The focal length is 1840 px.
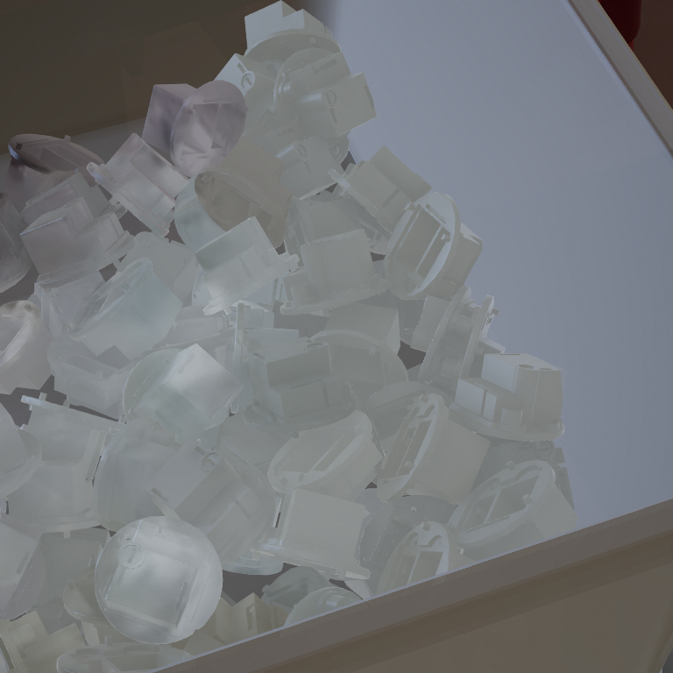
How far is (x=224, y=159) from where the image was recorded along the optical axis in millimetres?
498

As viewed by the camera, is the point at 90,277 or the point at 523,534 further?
the point at 90,277

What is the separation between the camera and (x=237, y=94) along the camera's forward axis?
1.745 ft

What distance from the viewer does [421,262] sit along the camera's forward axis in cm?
47.9

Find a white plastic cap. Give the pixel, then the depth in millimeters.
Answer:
(152, 598), 408 millimeters

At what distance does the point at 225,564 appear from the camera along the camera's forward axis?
44.5 centimetres

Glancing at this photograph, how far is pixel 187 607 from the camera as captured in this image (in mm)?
422

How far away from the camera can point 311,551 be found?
1.411 feet

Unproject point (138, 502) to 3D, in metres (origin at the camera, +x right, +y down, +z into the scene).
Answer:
(-0.048, 0.041, 0.449)

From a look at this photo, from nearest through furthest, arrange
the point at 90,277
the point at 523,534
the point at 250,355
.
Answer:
the point at 523,534, the point at 250,355, the point at 90,277

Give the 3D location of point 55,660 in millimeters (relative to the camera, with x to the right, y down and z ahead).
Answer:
(-64, 74, 418)

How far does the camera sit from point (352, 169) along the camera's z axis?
529 millimetres

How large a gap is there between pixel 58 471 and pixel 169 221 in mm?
91

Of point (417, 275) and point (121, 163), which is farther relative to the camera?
point (121, 163)

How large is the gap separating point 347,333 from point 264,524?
6.1cm

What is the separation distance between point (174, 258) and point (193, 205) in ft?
0.052

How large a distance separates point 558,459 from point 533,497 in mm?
40

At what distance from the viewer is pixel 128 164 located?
515 mm
